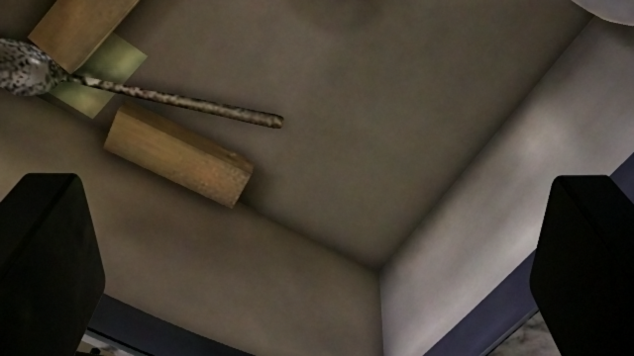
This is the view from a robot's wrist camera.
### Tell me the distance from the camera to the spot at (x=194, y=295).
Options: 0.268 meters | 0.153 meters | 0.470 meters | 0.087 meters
0.268 meters

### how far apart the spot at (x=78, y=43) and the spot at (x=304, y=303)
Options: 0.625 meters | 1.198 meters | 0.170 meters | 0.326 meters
0.170 meters

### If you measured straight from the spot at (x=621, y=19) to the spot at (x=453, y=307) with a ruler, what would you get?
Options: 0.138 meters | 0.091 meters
0.138 meters

